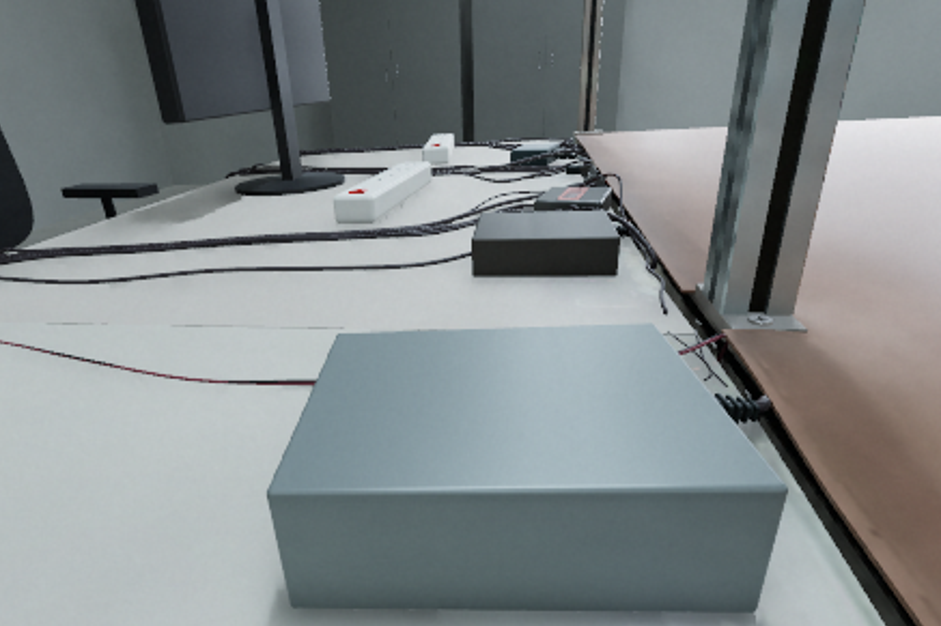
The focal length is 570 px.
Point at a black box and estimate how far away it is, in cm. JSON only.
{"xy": [545, 248], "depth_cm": 47.0}
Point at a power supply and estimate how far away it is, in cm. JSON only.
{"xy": [425, 521], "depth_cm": 17.0}
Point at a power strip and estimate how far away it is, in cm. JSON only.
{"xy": [369, 209], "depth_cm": 70.1}
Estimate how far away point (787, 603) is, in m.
0.181
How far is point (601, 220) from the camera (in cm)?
50.8
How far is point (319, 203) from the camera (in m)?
0.862
